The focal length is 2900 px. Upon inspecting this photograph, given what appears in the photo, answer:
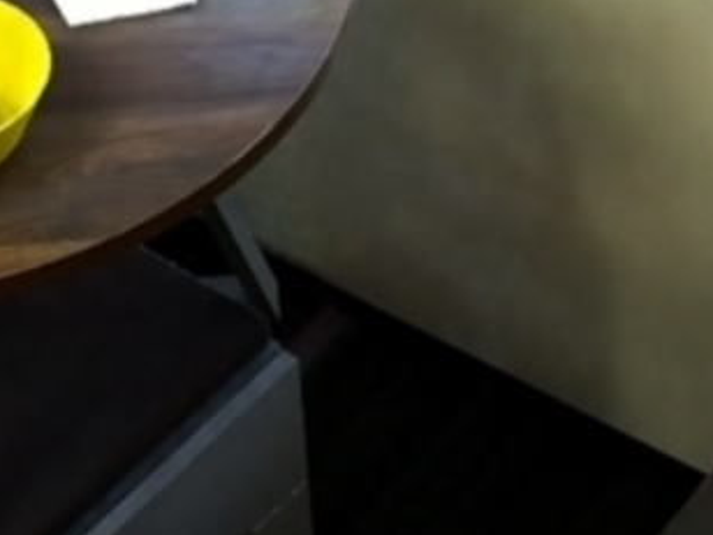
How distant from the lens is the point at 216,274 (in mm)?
3446

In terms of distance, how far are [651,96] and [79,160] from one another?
2.879ft

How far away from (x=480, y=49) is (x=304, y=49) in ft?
2.554

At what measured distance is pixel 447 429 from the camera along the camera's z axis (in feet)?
10.712

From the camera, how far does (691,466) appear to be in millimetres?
3170

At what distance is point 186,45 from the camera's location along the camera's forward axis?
2.191m

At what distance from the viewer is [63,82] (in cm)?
216.5

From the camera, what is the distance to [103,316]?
8.387ft

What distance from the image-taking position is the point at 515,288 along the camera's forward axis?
3.163 metres

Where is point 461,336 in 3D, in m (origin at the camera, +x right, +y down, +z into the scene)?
(0.119, 0.078, 3.283)

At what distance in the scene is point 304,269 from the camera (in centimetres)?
339.5

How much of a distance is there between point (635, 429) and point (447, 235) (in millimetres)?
295

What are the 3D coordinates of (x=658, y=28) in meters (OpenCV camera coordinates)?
(0.287, -0.226, 2.761)

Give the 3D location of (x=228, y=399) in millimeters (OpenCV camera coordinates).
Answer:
(-113, 116, 2541)

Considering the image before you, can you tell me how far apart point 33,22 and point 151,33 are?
0.123 m

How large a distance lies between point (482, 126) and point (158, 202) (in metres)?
0.991

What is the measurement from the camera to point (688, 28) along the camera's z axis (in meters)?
2.736

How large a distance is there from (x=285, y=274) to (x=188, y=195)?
1.341 m
